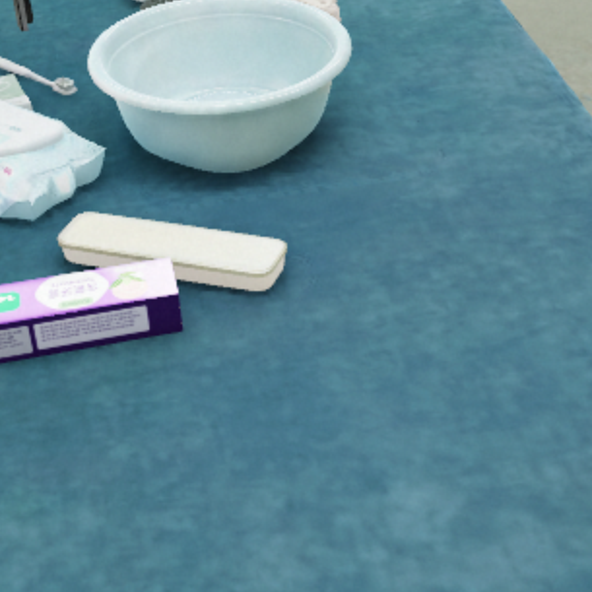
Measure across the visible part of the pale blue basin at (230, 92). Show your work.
Physical size ≈ 22.2 cm
Opposite edges: (97, 83), (331, 83)
Apparent size = 331 - 97 = 234 px
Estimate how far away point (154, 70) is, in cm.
140.1
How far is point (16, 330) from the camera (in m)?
1.038
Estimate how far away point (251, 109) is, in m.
1.223
